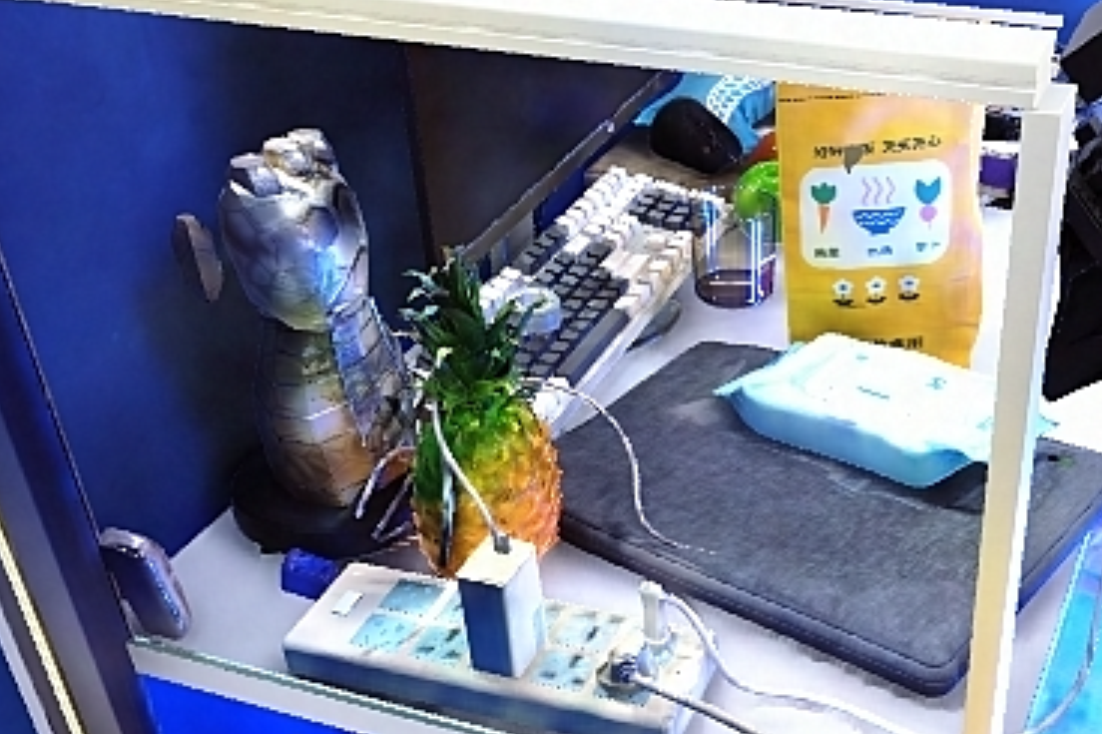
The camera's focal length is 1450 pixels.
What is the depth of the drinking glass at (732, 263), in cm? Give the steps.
Physical size ≈ 11.6 cm
Opposite edges: (732, 186), (732, 307)
Size in the image = 307 - 186 = 121 px
Distance from the camera = focal length * physical size / size in the image = 1450 * 11.6 / 121 = 139.0 cm
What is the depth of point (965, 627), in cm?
90.8
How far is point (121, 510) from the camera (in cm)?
96.7
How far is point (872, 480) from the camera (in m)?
1.045
